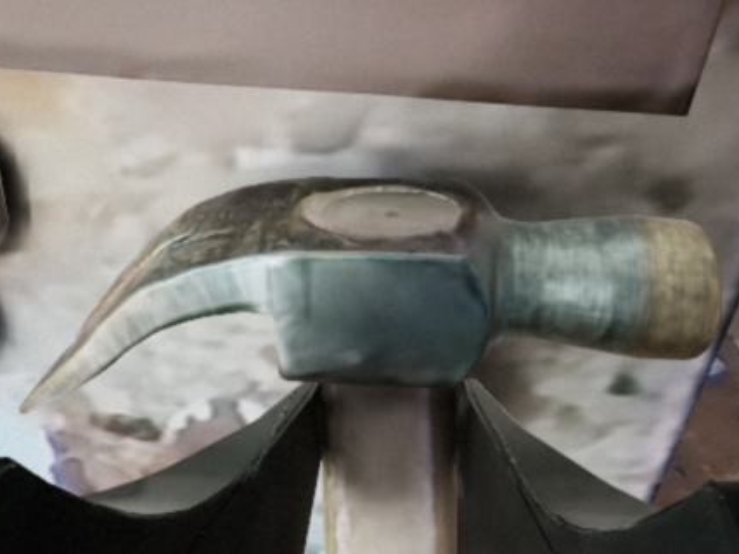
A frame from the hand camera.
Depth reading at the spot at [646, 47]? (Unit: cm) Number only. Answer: 8.9
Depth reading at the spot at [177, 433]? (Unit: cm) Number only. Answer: 21.2
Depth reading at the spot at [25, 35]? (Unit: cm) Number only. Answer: 9.6
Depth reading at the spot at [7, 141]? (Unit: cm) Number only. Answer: 15.8
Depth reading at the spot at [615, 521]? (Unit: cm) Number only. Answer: 6.3
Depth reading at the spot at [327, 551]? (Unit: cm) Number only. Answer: 16.4
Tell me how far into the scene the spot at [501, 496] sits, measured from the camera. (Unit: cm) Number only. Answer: 9.4
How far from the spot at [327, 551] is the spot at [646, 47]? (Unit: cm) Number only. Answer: 14.0
